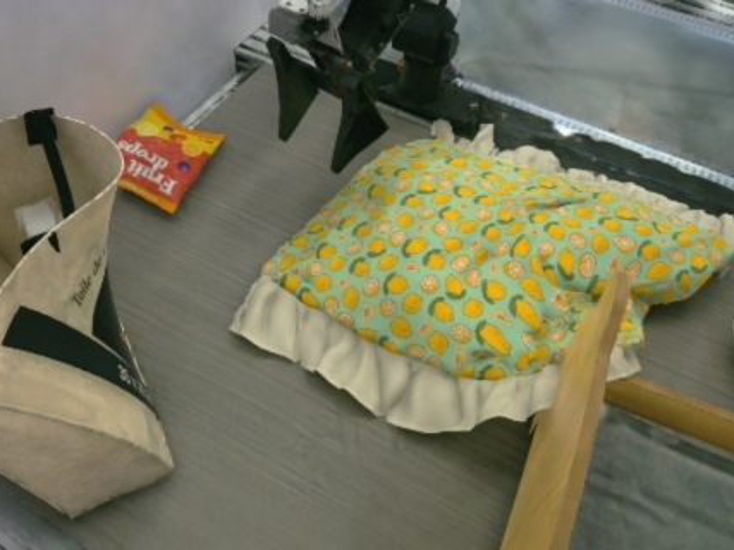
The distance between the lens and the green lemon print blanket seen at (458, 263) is 28 in.
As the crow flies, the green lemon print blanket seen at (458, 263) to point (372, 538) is 12 in.
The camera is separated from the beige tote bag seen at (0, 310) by 19 in.
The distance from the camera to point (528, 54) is 43 in.
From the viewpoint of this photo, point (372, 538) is 24 in away.
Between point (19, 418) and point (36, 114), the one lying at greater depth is point (36, 114).
